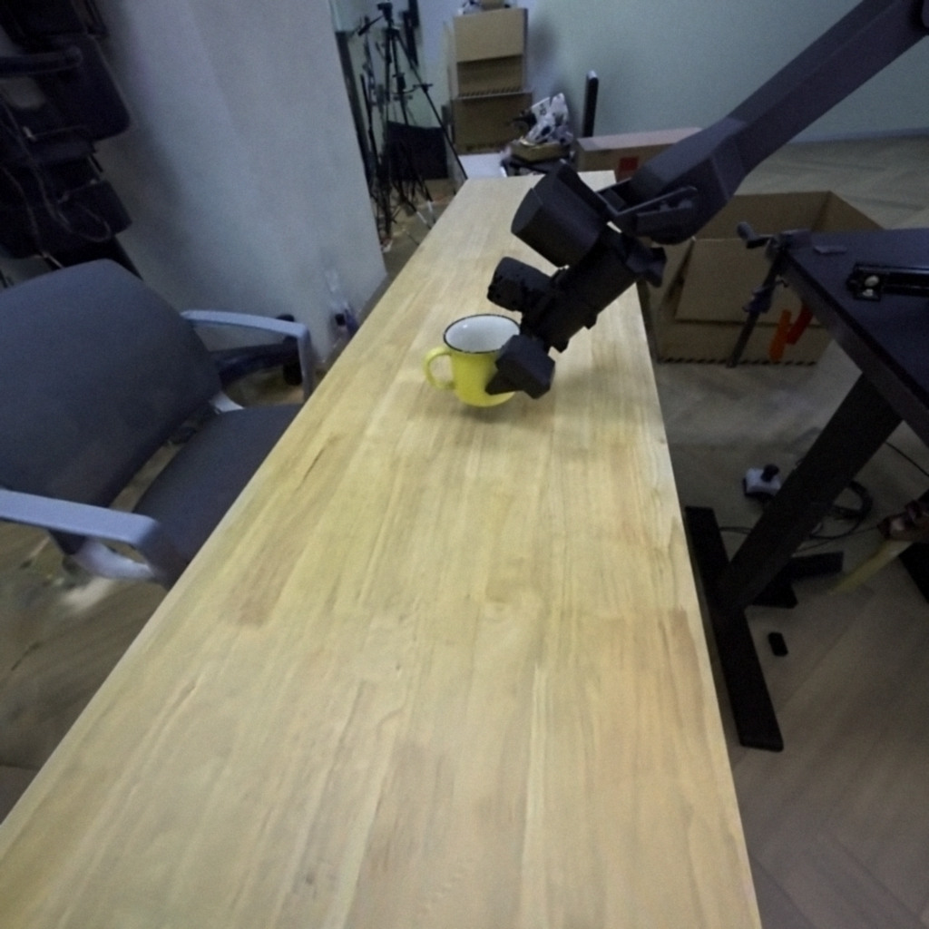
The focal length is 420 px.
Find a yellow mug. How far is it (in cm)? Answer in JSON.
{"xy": [474, 363], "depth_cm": 49.5}
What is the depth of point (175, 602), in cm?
41.8
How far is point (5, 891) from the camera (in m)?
0.28
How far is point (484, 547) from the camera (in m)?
0.43
